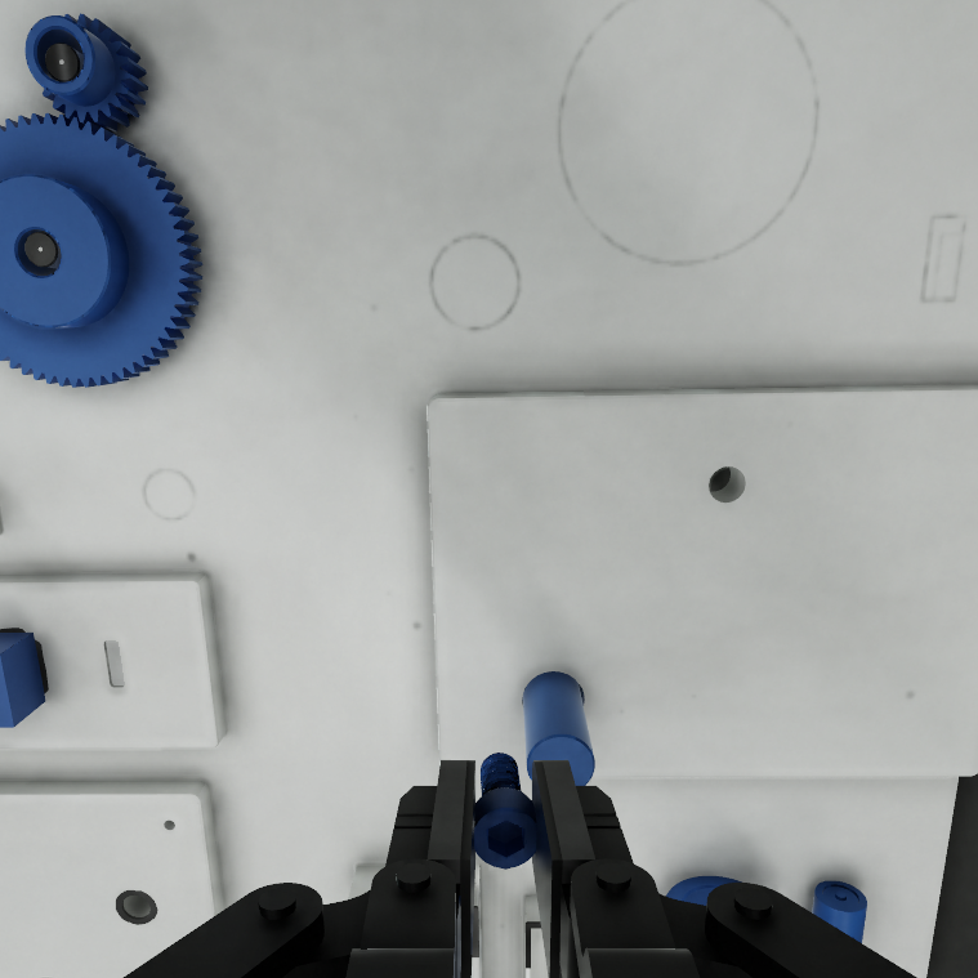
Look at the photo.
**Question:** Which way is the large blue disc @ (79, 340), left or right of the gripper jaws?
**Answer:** left

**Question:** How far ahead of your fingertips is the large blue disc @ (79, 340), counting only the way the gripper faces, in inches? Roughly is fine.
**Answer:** 3

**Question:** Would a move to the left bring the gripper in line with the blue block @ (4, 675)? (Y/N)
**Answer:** Y

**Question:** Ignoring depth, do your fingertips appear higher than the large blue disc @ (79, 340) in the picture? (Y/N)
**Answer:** N

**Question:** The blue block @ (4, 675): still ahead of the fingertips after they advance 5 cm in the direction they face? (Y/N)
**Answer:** Y

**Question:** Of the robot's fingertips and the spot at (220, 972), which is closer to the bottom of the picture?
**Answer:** the spot at (220, 972)

